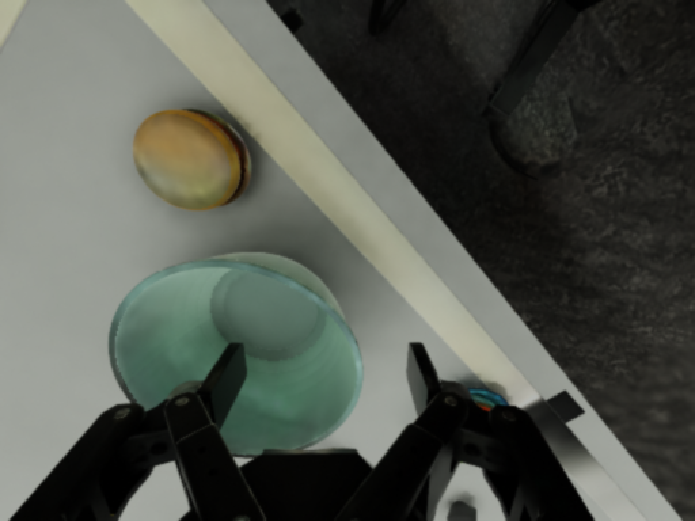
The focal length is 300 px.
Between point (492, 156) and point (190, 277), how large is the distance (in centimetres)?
101.3

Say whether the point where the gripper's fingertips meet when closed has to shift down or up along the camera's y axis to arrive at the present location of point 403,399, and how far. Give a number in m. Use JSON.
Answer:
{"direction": "down", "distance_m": 0.100}

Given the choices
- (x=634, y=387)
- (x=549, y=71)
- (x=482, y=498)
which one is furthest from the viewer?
(x=634, y=387)

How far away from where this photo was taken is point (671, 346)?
4.214 ft

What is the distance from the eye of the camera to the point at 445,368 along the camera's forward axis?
0.299 meters

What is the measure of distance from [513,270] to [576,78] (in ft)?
2.078

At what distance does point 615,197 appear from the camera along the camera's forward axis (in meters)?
1.025

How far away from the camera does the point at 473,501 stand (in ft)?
1.275

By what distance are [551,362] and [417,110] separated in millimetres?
833

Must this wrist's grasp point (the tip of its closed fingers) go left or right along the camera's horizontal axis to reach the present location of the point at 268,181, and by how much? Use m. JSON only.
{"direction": "left", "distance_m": 0.049}

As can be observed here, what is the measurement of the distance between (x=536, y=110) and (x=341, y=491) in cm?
114.6

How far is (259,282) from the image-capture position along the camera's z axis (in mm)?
256

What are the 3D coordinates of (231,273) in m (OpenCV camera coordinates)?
(-0.098, 0.011, 0.250)

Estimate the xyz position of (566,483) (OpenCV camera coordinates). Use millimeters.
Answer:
(59, 60, 80)

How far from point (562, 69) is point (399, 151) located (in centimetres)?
51.5

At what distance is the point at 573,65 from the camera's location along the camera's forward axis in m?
0.870

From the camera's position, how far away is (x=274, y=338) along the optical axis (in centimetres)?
27.9

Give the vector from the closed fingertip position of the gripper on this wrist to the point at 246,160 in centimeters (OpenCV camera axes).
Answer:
(-5.9, -11.7, 3.8)

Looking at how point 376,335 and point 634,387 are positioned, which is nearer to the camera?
point 376,335

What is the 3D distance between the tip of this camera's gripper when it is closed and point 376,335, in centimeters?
12.3

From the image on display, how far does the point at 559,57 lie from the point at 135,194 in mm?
1138

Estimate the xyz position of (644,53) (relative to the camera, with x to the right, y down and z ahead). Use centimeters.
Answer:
(85.7, -59.8, 86.0)

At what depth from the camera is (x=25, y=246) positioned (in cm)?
24.2

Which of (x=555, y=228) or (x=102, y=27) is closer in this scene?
(x=102, y=27)

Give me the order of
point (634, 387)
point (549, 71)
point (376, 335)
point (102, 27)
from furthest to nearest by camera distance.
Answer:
1. point (634, 387)
2. point (549, 71)
3. point (376, 335)
4. point (102, 27)

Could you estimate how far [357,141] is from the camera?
0.214m

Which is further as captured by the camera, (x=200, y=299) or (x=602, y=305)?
(x=602, y=305)
